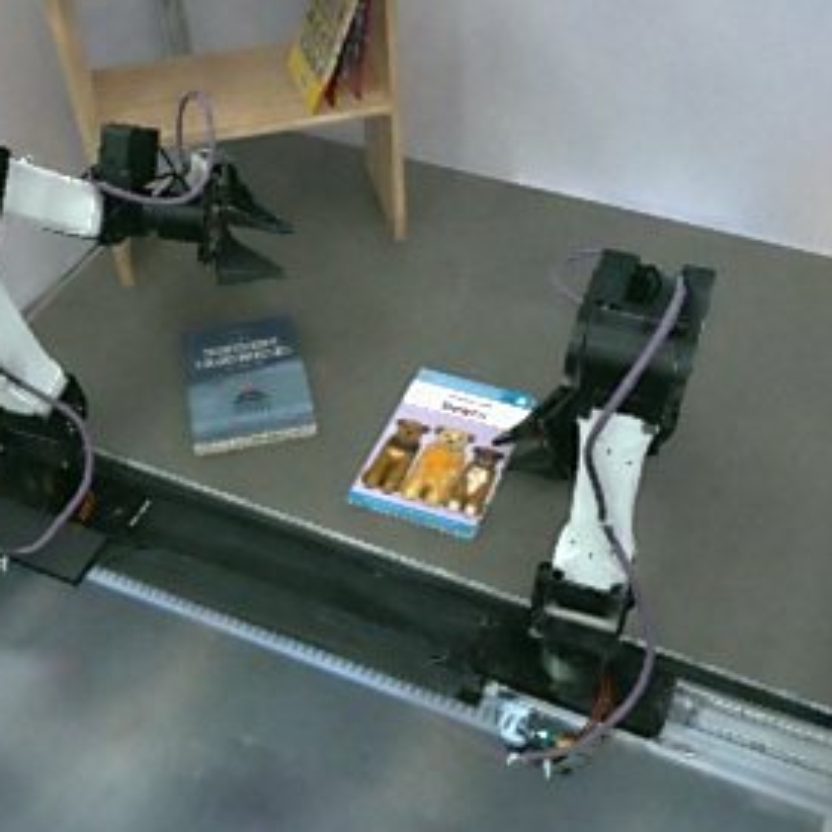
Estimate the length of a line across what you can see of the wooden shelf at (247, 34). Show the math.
Actual size ≈ 40.2 cm
Opposite edges: (55, 44), (397, 27)
Apparent size = √((397 - 55)² + (44 - 27)²) = 342 px
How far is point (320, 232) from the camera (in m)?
1.588
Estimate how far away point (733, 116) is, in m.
1.457
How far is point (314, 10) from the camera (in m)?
1.397
